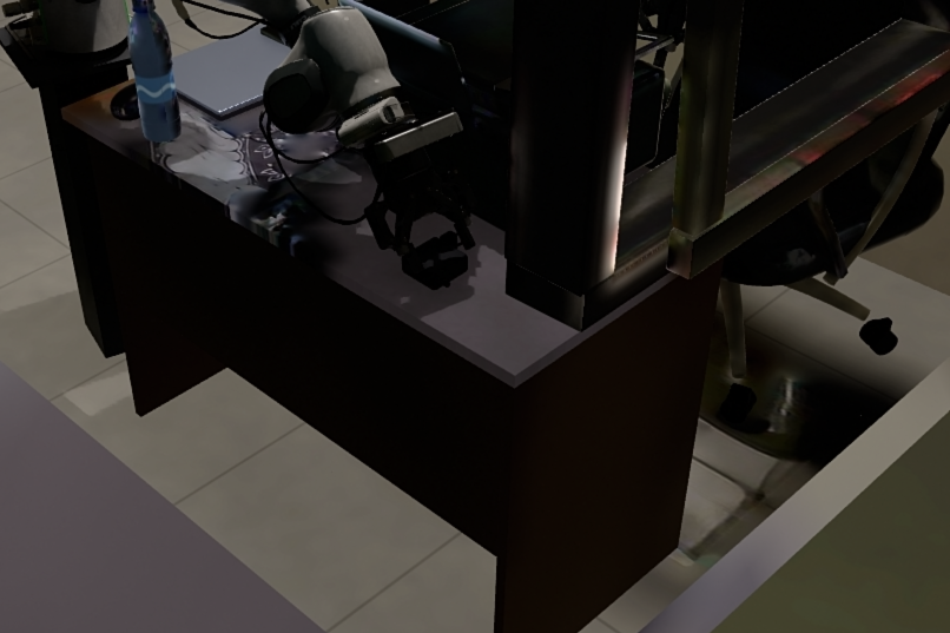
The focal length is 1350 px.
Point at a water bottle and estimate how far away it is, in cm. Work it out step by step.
Location: (147, 78)
Endpoints: (144, 11), (163, 142)
Apparent span = √((163 - 144)² + (142 - 11)²) = 132 px
Real span ≈ 20.8 cm
Depth = focal length × real span / apparent span = 1350 × 20.8 / 132 = 212.7 cm
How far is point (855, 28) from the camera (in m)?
2.37
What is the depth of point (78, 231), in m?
2.54
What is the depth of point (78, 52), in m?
2.28
